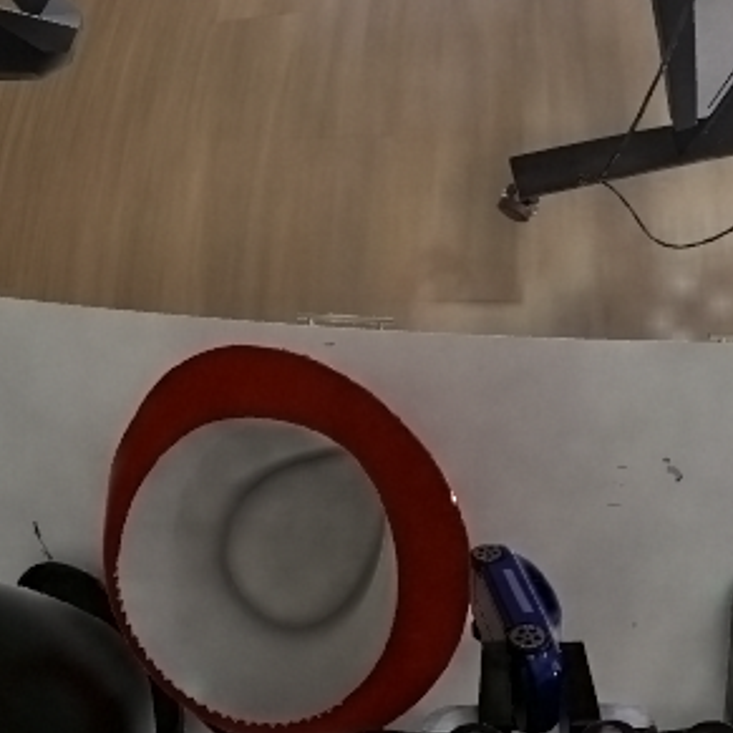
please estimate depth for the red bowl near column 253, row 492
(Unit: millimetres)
Estimated at 374mm.

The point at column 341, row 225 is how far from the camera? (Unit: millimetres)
1002mm or so.

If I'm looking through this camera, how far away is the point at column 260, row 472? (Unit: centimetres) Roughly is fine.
Estimated at 37cm.

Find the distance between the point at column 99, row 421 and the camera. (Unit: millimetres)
It's 410mm away.

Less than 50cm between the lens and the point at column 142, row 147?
no

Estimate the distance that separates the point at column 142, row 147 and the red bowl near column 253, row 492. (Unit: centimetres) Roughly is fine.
approx 101cm

